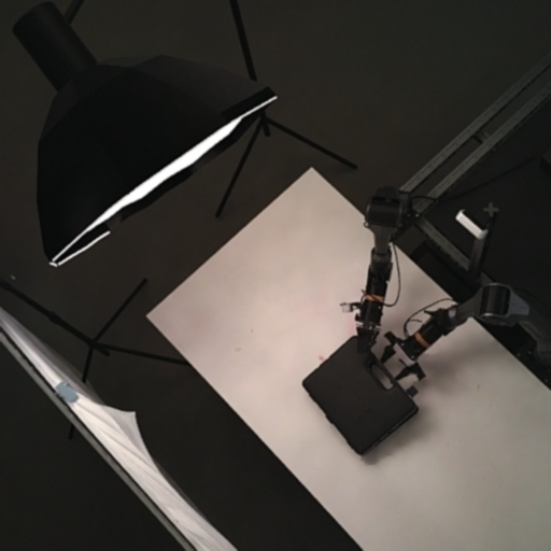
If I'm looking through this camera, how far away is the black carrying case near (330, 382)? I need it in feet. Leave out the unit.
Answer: 9.6
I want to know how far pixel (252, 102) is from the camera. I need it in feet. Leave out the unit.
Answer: 6.9
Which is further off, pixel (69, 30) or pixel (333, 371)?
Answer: pixel (333, 371)
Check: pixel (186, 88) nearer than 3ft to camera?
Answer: No.
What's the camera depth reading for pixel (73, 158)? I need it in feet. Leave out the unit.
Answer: 6.7
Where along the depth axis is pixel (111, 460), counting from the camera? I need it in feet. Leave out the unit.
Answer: 6.9
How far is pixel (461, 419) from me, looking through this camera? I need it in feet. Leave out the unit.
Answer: 9.6
